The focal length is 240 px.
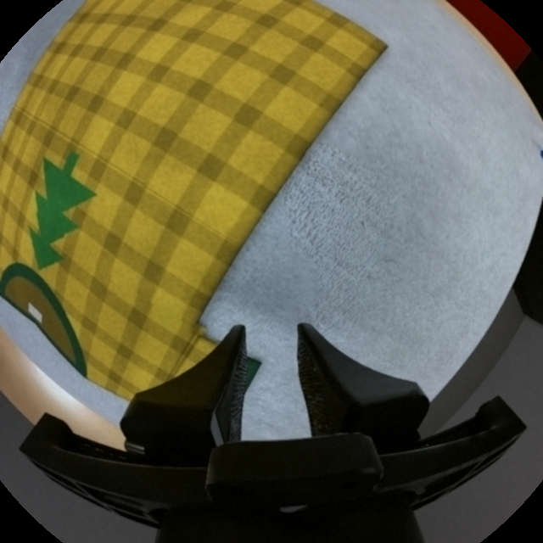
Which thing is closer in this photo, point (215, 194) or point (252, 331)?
point (215, 194)

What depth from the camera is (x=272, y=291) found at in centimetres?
16.3

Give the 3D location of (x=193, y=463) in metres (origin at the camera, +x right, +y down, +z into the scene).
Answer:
(-0.019, 0.046, 0.042)

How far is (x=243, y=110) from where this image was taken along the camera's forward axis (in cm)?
12.6

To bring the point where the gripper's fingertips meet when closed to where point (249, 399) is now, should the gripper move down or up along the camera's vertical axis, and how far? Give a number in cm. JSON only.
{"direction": "down", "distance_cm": 8.0}

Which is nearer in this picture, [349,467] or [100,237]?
[349,467]

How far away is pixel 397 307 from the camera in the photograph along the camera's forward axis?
172 mm

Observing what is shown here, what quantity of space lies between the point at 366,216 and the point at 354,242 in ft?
0.067

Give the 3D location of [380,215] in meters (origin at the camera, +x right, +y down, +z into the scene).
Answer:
(0.077, -0.040, 0.152)

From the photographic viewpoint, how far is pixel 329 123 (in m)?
0.135

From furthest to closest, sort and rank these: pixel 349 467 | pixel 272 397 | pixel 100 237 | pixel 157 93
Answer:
pixel 272 397, pixel 100 237, pixel 157 93, pixel 349 467

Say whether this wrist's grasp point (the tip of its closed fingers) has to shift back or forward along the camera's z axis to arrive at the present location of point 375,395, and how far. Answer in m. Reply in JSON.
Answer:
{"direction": "back", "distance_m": 0.069}

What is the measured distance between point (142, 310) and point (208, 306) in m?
0.052

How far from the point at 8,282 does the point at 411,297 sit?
411 mm

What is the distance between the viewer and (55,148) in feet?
0.390

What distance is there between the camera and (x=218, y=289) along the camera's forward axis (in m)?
0.161

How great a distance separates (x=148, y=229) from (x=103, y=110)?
10.6cm

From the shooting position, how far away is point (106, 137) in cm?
12.3

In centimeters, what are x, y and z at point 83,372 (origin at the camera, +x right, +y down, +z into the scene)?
(-19.4, 10.4, 17.3)

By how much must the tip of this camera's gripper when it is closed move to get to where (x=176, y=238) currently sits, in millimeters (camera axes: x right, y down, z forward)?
(-63, -56, 33)

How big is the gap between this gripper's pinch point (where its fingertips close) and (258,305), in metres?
0.055

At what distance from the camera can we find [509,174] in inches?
5.64

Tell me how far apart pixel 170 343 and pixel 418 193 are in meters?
0.223

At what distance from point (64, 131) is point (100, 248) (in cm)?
11.1

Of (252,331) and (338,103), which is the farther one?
(252,331)

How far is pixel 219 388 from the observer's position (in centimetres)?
5.4

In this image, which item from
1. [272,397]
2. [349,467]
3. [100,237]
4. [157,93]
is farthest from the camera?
[272,397]
